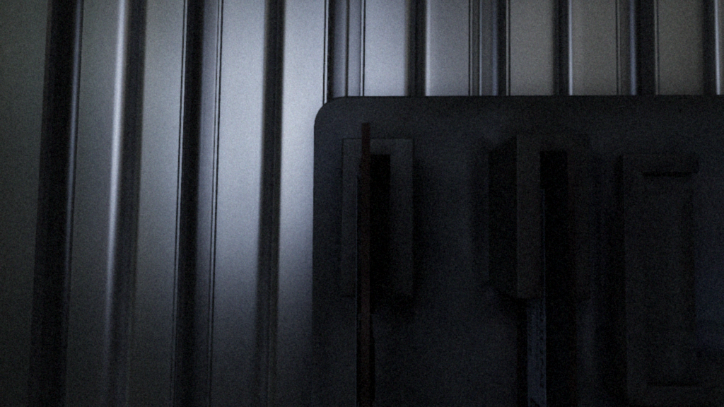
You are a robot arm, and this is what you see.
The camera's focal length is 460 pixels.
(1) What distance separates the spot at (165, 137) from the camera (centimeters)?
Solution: Approximately 13.0 cm.
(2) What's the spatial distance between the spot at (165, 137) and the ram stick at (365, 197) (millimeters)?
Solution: Estimated: 82 mm.
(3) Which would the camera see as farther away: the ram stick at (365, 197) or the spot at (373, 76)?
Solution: The spot at (373, 76) lies farther out.
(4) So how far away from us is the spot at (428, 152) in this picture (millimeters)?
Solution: About 119 mm from the camera.
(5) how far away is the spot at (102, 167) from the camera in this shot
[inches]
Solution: I'd estimate 5.1 in.
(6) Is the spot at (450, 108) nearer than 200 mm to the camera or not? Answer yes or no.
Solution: yes
